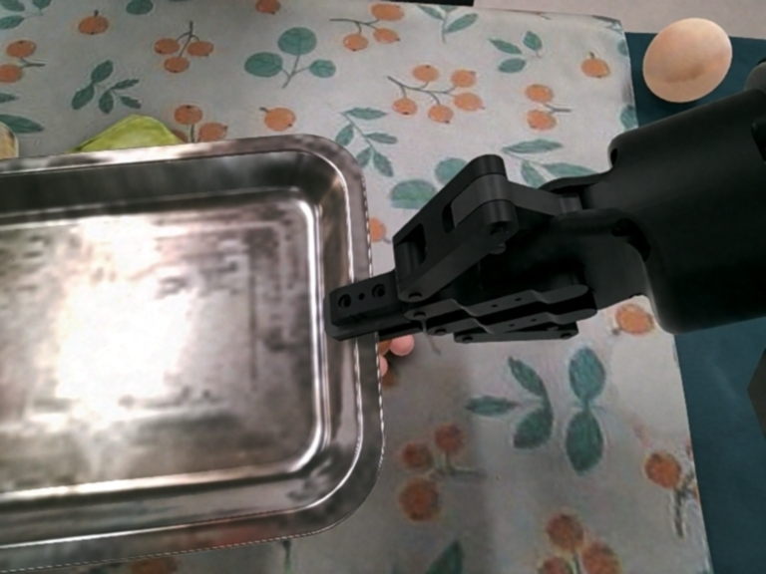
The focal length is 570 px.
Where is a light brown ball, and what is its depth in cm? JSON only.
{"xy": [677, 57], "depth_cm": 43.9}
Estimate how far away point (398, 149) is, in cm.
44.8
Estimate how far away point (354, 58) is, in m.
0.490
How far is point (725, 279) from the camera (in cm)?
17.1
